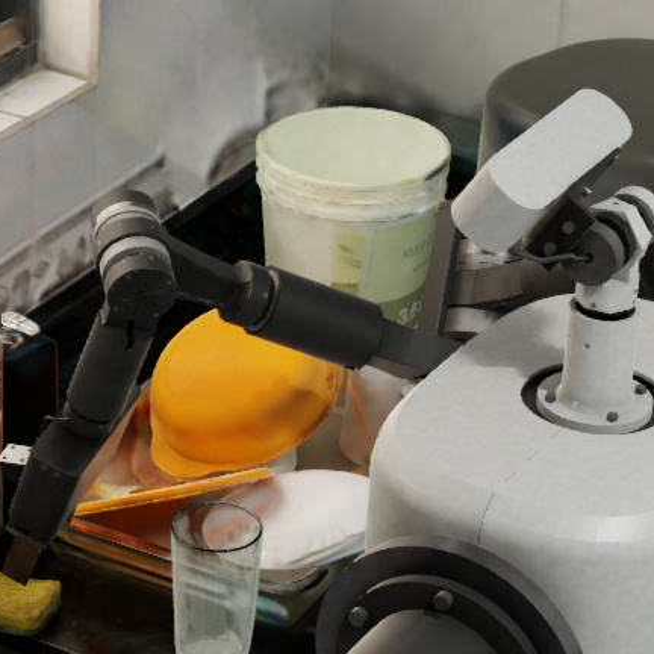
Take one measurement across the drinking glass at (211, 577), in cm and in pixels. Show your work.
True size ~ 7.1 cm
Edges: (172, 577), (258, 577)
Size in the image = 258 - 172 = 86 px
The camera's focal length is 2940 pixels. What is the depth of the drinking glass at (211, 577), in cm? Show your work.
Depth = focal length * true size / size in the image = 2940 * 7.1 / 86 = 242.7 cm
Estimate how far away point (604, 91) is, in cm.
280.1
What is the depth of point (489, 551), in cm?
169.1
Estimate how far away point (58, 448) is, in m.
2.360
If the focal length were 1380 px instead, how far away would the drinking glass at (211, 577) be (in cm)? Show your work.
Depth = focal length * true size / size in the image = 1380 * 7.1 / 86 = 113.9 cm
